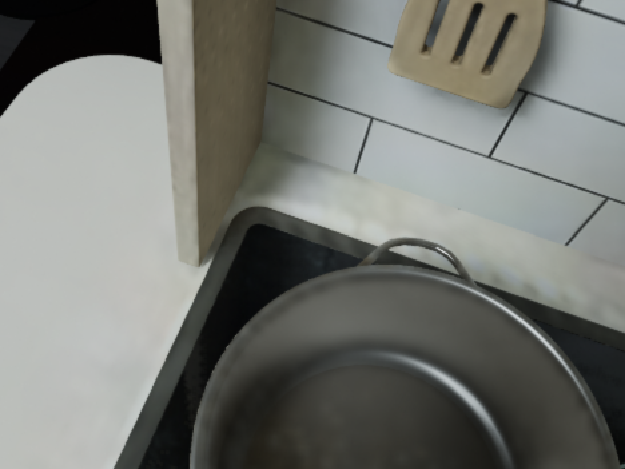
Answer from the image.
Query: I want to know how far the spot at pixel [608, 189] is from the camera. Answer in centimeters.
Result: 26.6 cm.
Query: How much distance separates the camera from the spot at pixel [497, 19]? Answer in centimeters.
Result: 19.3 cm.
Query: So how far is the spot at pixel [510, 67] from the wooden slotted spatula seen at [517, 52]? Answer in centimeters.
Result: 0.6 cm.
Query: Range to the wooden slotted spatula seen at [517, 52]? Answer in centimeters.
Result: 20.0 cm.
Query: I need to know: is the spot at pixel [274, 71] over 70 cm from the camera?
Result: No.
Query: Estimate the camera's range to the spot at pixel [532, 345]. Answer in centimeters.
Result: 21.5 cm.
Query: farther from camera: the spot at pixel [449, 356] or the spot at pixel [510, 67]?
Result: The spot at pixel [449, 356].
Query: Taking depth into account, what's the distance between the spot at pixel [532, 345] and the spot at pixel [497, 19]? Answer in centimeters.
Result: 10.0 cm.
